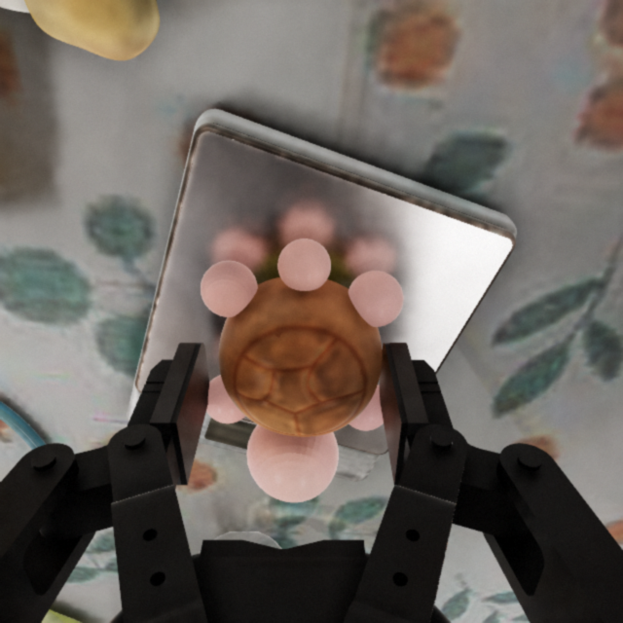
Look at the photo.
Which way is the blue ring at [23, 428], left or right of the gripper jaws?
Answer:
left
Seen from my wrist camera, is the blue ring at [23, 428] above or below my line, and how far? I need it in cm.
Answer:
down by 5.2
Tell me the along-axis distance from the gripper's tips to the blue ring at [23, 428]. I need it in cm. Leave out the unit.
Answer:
3.0
